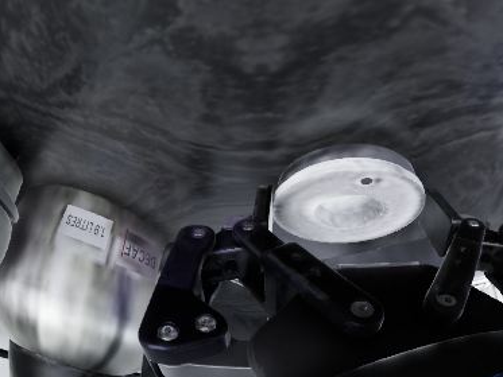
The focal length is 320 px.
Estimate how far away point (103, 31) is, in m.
0.100
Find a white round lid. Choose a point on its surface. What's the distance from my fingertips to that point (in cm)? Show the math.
Where the fingertips would meet: at (346, 194), depth ≈ 17.6 cm
White round lid: at (355, 206), depth ≈ 17.8 cm
Ahead = object depth - fingertip depth = 17.8 - 17.6 = 0.2 cm
Right of the fingertips ≈ 0.6 cm
Down from the fingertips ≈ 0.8 cm
Distance = sqrt(ahead^2 + right^2 + down^2) = sqrt(0.2^2 + 0.6^2 + 0.8^2) = 1.0 cm
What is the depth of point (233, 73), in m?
0.118
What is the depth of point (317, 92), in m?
0.126
